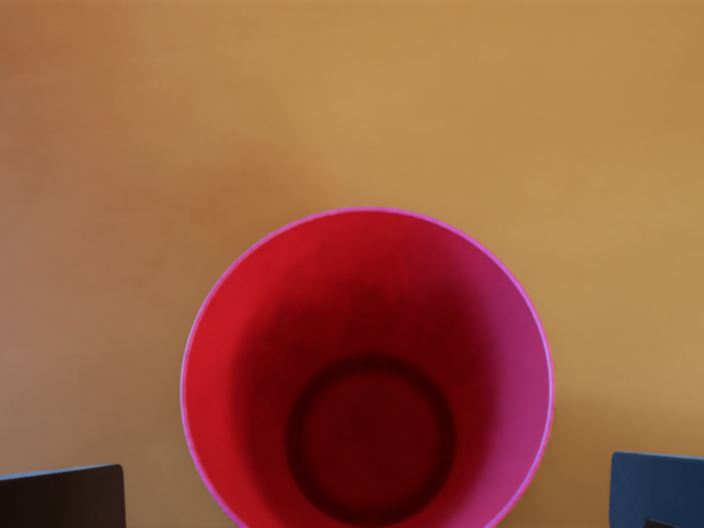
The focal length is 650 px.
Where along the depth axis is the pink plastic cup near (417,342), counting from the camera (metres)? approximately 0.204 m
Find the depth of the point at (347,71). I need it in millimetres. approximately 276 mm
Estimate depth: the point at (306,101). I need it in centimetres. approximately 27.0 cm
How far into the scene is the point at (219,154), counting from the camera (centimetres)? approximately 26.1 cm
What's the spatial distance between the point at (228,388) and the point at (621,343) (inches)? approximately 5.5 in
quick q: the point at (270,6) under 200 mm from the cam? no
